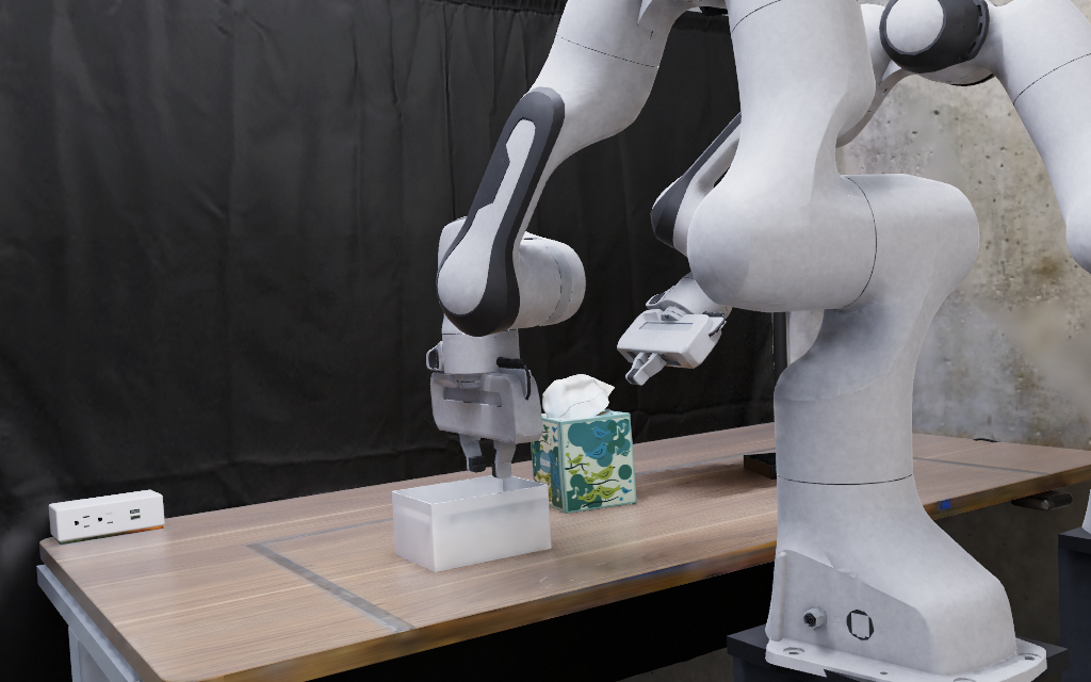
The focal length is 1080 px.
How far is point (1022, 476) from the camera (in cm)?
158.8
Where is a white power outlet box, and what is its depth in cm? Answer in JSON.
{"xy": [100, 523], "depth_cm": 149.8}
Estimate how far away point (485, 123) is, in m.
1.909
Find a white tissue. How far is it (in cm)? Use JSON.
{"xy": [582, 387], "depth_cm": 156.7}
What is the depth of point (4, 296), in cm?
149.1
